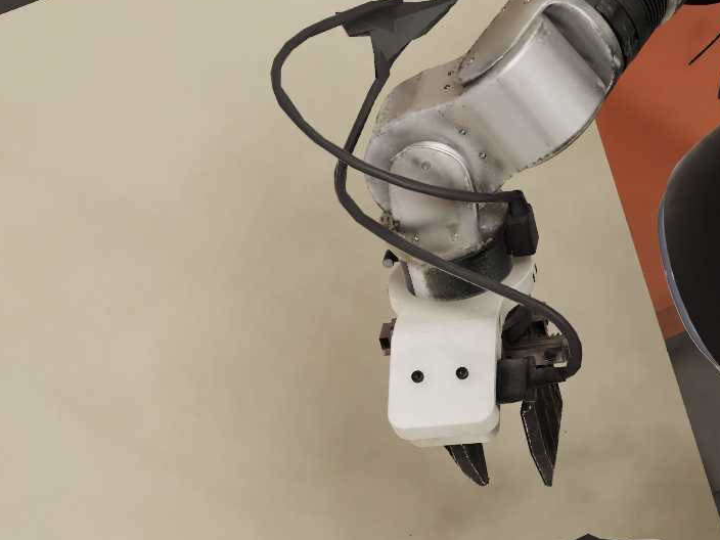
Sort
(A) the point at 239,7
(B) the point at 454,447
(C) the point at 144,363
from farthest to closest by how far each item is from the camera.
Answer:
(A) the point at 239,7
(C) the point at 144,363
(B) the point at 454,447

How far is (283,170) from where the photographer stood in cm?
157.5

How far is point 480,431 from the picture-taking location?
3.961 ft

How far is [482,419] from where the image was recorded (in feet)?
3.94

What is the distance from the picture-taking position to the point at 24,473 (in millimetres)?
1521

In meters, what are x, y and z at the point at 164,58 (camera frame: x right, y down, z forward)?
(-0.114, -0.122, 1.638)

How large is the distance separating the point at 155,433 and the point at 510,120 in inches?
15.36

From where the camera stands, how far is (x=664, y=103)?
2441mm

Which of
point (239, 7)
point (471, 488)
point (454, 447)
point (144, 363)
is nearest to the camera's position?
point (454, 447)

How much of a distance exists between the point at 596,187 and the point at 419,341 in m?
0.31

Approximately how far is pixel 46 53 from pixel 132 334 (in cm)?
21.0

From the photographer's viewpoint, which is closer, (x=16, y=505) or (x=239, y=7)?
(x=16, y=505)

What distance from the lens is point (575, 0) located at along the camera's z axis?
1.21 meters

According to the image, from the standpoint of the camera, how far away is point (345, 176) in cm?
126.8

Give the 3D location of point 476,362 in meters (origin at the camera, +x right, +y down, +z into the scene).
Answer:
(0.050, 0.040, 1.215)

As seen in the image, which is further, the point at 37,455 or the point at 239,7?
the point at 239,7

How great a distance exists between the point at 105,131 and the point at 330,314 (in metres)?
0.20

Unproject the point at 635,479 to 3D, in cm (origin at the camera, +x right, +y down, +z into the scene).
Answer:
(13.8, 10.5, 141.6)

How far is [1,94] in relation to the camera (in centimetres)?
166.0

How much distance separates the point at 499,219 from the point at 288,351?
29.5 cm

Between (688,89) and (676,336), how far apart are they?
23.1 cm

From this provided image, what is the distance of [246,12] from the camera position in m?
1.64

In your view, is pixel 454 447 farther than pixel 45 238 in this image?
No
